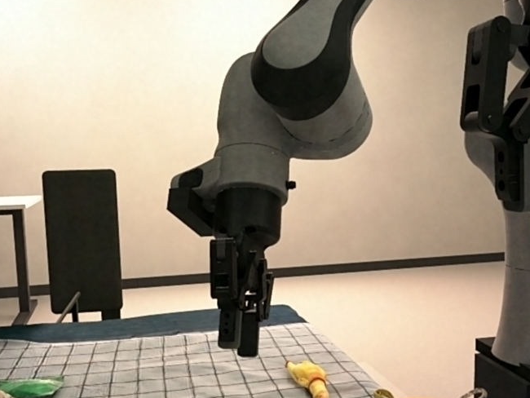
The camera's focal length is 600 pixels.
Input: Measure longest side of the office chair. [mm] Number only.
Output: 444
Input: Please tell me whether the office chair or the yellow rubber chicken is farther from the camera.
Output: office chair
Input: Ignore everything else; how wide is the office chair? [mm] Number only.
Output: 219
